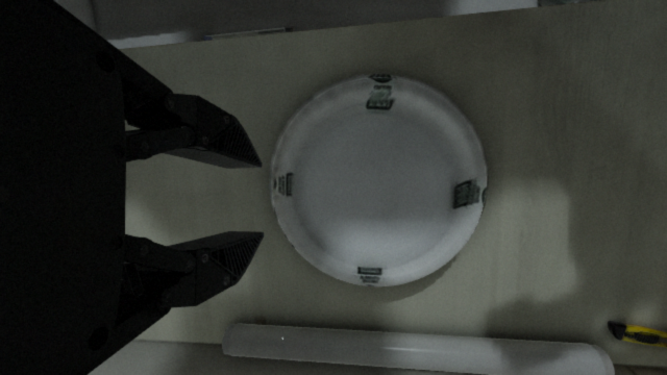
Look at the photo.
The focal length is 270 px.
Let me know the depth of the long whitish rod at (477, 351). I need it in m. ~0.290 meters.
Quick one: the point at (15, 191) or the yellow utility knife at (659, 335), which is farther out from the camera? The yellow utility knife at (659, 335).
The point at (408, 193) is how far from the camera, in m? ~0.257 meters.
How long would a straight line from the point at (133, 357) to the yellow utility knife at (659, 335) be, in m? ~0.599 meters.
